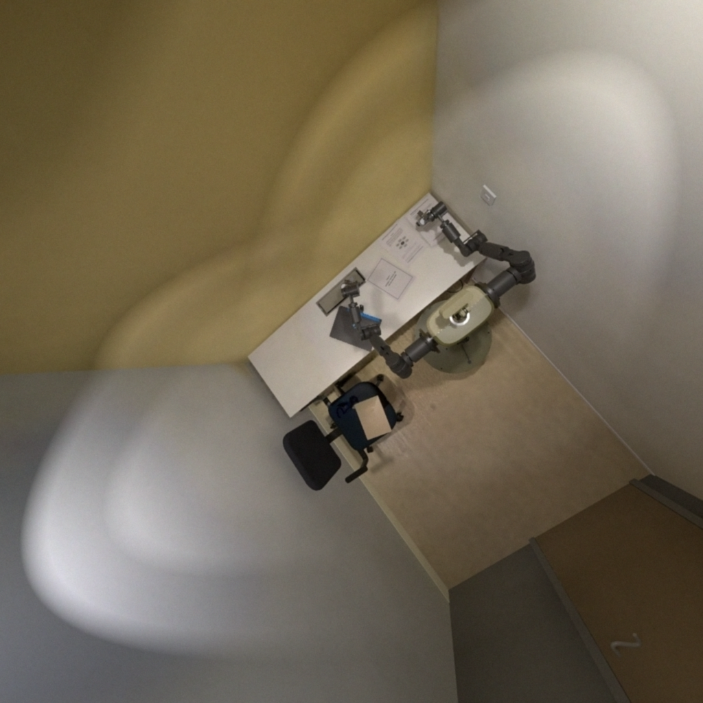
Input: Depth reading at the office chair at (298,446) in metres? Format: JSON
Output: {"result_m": 1.96}
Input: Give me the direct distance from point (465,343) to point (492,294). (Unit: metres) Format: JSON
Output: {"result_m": 0.93}
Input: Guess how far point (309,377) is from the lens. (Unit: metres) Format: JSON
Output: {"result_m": 2.20}
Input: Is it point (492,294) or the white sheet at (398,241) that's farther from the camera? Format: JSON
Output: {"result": "white sheet at (398,241)"}
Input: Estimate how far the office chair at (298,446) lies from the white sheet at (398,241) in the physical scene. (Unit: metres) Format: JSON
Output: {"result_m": 1.58}
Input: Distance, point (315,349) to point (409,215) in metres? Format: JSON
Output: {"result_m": 1.16}
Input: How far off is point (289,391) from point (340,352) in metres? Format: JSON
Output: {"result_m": 0.51}
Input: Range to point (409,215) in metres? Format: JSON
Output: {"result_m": 2.01}
